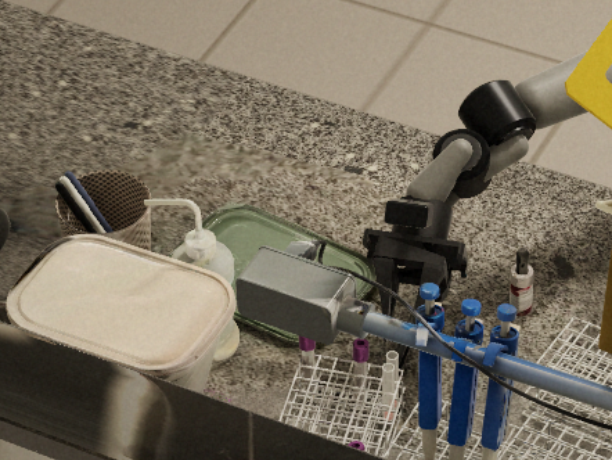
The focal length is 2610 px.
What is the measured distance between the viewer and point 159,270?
2.573 meters

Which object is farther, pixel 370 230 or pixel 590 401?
pixel 370 230

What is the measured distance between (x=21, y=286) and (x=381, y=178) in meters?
0.494

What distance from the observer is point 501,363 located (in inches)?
88.46

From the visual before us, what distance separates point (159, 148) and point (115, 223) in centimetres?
18.0

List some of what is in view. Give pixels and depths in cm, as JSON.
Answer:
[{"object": "grey box", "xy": [276, 297], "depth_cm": 230.5}, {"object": "cream bin lid", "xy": [118, 312], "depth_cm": 253.2}, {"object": "pipette", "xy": [429, 391], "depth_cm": 232.7}]

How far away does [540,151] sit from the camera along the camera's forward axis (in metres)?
4.220

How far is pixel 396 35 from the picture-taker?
14.604 ft

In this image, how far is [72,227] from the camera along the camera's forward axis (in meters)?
2.666

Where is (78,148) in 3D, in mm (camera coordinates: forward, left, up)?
(2932, 255, 91)

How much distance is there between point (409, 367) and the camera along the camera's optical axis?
8.748 feet

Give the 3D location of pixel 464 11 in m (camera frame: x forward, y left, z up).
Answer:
(4.494, -0.273, 0.375)

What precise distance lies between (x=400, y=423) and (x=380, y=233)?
19.2 cm

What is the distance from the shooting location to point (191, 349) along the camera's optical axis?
2494 millimetres

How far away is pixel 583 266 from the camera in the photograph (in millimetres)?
2770

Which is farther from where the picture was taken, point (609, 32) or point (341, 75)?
point (341, 75)

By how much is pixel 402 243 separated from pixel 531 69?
6.007ft

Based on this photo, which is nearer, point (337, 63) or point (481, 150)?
point (481, 150)
